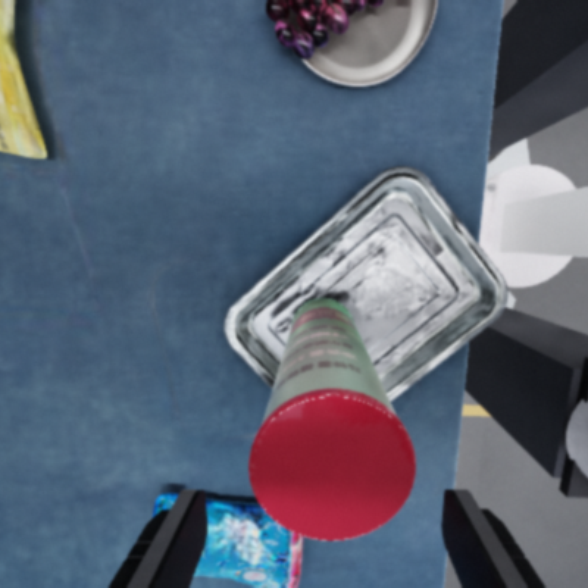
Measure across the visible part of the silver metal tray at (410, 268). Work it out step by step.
Actual span ≈ 18.7 cm
Edges: (309, 236), (422, 377)
Span in the image = √((422 − 309)² + (377 − 236)²) = 181 px
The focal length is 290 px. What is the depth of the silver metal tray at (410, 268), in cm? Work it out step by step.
Distance from the camera = focal length × actual span ÷ span in the image = 290 × 18.7 ÷ 181 = 30.0 cm
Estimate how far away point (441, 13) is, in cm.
26.7
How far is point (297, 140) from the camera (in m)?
0.285
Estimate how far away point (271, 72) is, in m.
0.275
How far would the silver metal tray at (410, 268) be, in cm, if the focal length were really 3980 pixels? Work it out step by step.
Distance from the camera = focal length × actual span ÷ span in the image = 3980 × 18.7 ÷ 181 = 411.2 cm
